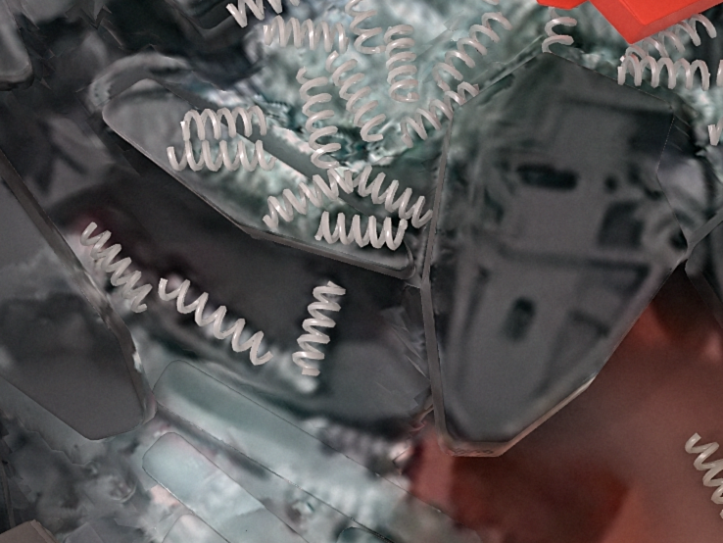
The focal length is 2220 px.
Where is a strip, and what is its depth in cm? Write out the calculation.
Pixel: (284, 444)
Edges: (303, 492), (330, 446)
Size in pixels = √((330 − 303)² + (492 − 446)²) = 53 px
True size ≈ 1.1 cm
Depth = focal length × true size / size in pixels = 2220 × 1.1 / 53 = 46.1 cm
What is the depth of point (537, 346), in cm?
43.5
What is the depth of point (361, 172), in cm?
46.1
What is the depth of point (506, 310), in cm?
43.7
